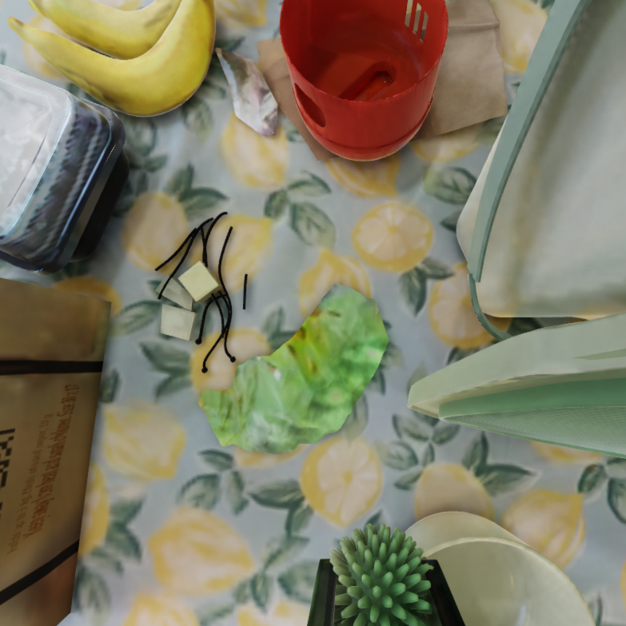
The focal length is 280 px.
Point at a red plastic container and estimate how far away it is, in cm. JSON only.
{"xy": [338, 66], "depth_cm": 25.4}
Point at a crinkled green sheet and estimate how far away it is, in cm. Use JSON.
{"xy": [281, 412], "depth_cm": 24.3}
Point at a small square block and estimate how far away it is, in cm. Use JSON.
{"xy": [177, 325], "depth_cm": 26.0}
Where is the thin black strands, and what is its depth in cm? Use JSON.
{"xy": [233, 360], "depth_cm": 25.7}
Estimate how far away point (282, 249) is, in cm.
26.5
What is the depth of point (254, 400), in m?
0.252
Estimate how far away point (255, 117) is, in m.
0.266
